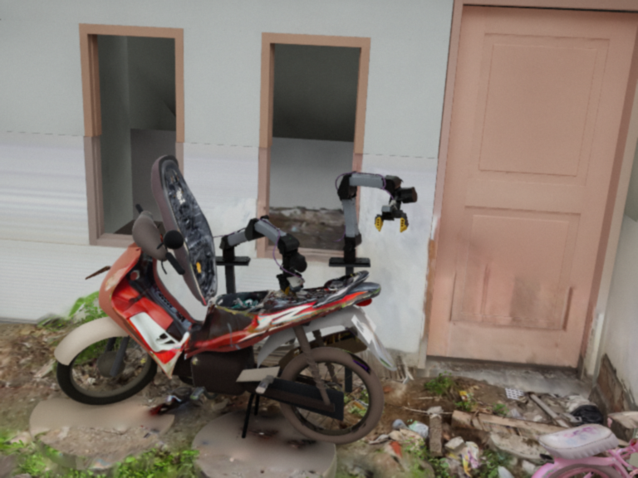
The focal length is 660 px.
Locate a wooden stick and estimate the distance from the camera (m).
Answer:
[559,422], 3.393 m

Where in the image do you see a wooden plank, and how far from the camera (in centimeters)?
(482,421), 331.6 centimeters

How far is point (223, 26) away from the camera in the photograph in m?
3.352

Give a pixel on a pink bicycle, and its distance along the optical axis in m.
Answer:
[561,443], 2.557 m

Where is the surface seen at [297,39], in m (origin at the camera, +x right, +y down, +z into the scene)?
(-0.106, -1.004, 3.334)

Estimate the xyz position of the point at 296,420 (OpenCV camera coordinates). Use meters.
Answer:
(-0.106, 0.871, 3.186)

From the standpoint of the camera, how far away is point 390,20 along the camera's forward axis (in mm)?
3268

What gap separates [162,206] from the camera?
2.897 meters

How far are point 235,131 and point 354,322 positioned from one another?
126.4 centimetres

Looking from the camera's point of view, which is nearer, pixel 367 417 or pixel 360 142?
pixel 367 417

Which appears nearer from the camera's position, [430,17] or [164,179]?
[164,179]

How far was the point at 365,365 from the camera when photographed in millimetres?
3040

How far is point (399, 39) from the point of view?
328.9cm

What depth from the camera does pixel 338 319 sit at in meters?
2.932

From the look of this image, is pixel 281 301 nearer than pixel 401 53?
Yes

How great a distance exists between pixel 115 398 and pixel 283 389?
92.2cm

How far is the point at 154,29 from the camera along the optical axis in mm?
3387

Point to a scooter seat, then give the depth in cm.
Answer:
[170, 197], 292.1 cm

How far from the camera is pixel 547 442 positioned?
256.4 centimetres

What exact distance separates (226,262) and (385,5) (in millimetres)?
1501

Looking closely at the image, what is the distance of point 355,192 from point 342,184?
0.092 metres
